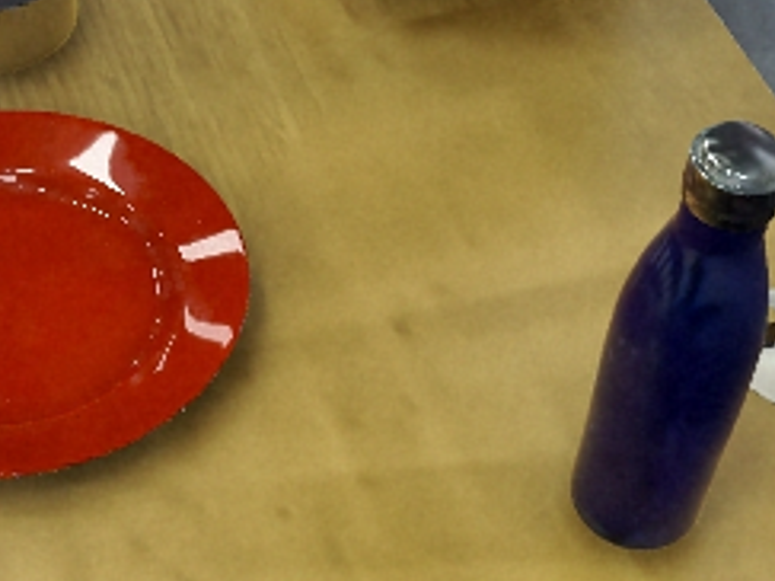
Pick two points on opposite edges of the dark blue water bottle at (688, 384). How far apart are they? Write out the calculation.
True size ≈ 7.1 cm
Edges: (599, 358), (745, 401)
Size in pixels = √((745 − 599)² + (401 − 358)²) = 152 px
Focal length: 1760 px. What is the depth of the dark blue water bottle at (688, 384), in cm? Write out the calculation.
Depth = focal length × true size ÷ size in pixels = 1760 × 7.1 ÷ 152 = 82.2 cm
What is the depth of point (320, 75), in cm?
110.6
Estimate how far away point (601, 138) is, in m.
1.106
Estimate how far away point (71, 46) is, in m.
1.089
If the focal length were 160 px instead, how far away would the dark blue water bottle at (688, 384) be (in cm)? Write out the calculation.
Depth = focal length × true size ÷ size in pixels = 160 × 7.1 ÷ 152 = 7.5 cm
